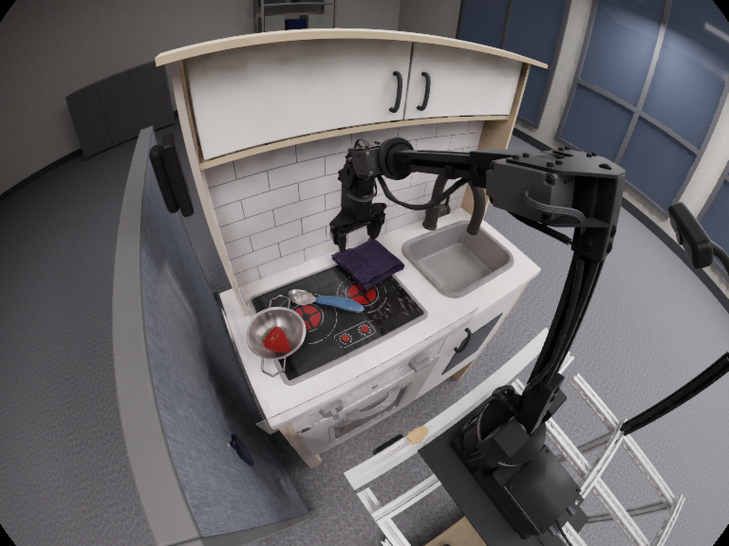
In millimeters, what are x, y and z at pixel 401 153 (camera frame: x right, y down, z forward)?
(39, -127, 304)

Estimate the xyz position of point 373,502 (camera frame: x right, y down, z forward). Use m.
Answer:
(0.013, 0.320, 0.340)

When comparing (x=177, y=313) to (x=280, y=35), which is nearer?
(x=280, y=35)

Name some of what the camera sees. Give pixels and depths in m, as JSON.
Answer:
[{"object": "toy oven door", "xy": [314, 440], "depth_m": 0.582}, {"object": "red toy food", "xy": [272, 338], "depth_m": 0.440}, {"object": "blue handled metal spoon", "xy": [308, 299], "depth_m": 0.542}, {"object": "silver metal container", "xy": [295, 326], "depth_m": 0.493}, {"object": "purple towel", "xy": [369, 271], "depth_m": 0.583}]

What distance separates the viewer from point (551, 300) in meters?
1.43

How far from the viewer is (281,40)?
0.23m

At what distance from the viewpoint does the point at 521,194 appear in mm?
155

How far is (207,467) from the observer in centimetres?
25.6

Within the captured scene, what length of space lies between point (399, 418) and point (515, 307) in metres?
0.81

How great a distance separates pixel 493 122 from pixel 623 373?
144.2 centimetres

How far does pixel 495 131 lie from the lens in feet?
1.96

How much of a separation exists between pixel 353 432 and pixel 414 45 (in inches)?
32.95

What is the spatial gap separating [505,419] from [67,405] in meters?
1.65

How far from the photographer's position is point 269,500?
0.41 meters

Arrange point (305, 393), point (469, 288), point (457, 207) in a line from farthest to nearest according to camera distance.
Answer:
point (457, 207)
point (469, 288)
point (305, 393)

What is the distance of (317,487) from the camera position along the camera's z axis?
2.678 feet

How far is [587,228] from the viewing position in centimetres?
15.4

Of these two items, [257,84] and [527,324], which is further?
[527,324]
